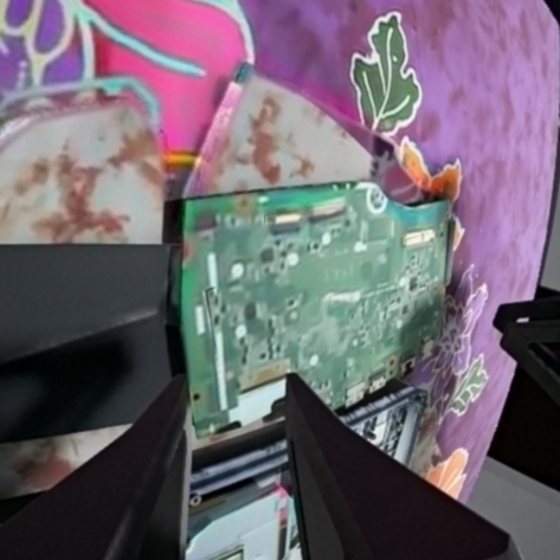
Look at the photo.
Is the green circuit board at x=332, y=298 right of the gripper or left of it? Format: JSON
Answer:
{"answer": "right"}
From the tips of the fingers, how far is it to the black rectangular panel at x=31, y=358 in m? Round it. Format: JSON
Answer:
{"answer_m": 0.07}
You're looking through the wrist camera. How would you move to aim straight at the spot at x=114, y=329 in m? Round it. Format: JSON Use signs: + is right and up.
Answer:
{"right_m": -0.04, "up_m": 0.00}
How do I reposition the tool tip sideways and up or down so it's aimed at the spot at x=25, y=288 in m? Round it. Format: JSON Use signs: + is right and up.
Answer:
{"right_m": -0.06, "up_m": 0.02}
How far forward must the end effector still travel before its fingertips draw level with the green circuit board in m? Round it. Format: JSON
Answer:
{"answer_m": 0.07}
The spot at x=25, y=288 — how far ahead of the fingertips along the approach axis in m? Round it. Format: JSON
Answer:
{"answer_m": 0.02}
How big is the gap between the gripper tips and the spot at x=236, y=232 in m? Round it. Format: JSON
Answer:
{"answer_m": 0.06}
